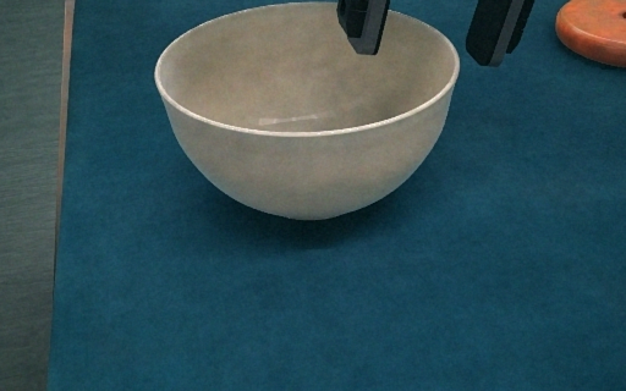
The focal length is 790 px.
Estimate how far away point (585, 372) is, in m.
0.252
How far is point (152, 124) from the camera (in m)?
0.393
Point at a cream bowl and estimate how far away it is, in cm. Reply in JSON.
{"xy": [254, 78], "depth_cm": 36.1}
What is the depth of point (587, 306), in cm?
27.6
